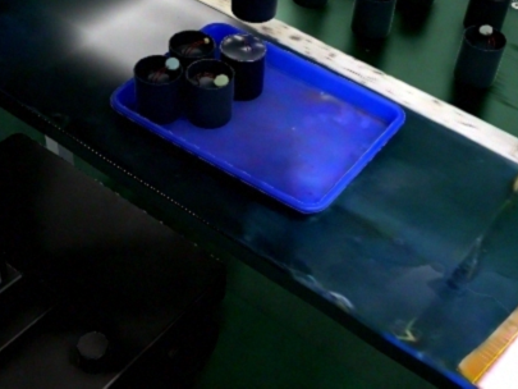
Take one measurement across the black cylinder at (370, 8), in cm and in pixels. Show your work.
Actual size ~ 6.2 cm
Edge pixels: (353, 5), (393, 12)
Size in the image = sqrt((393 - 353)**2 + (12 - 5)**2) = 41 px
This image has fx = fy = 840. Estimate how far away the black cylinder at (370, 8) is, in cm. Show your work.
Distance = focal length * actual size / size in the image = 840 * 6.2 / 41 = 127.0 cm
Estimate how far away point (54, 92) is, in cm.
114.1
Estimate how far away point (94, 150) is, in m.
1.071
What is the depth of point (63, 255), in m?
1.552
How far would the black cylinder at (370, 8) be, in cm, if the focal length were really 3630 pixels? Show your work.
Distance = focal length * actual size / size in the image = 3630 * 6.2 / 41 = 548.9 cm
